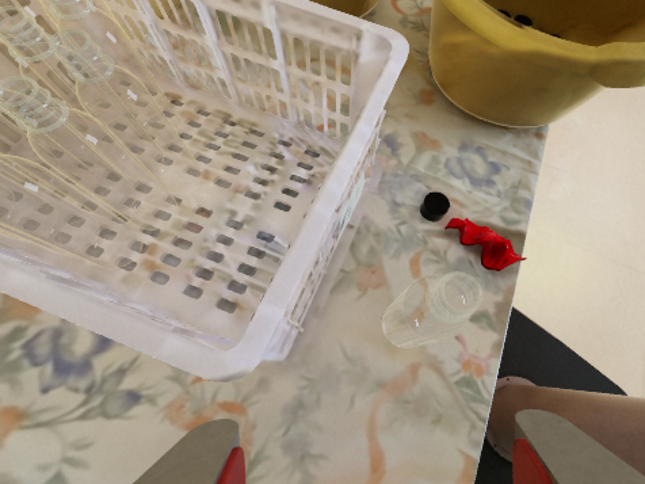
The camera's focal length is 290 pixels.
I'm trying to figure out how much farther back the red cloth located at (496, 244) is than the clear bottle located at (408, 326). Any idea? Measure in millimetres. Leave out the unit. 119
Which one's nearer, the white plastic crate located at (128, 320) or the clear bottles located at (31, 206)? white plastic crate
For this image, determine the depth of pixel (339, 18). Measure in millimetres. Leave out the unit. 280
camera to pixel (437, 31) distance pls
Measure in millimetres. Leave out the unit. 409
